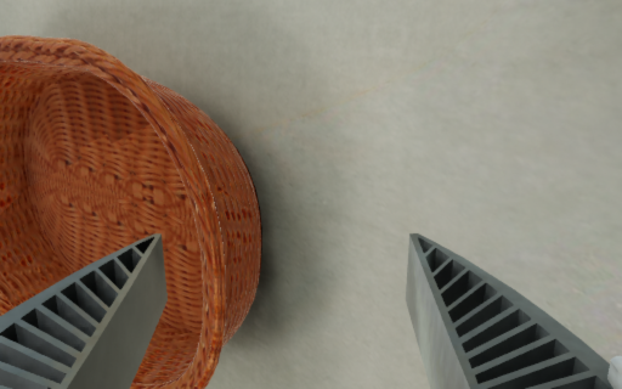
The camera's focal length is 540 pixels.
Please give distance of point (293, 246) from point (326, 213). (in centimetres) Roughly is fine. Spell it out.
three centimetres
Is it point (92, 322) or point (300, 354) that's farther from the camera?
point (300, 354)
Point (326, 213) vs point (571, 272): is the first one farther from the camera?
yes
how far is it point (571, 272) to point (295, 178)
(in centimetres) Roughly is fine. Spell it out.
fifteen centimetres
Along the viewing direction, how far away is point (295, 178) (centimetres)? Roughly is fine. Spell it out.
thirty-two centimetres
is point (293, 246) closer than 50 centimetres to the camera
yes
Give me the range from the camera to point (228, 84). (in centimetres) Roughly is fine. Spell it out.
thirty-three centimetres
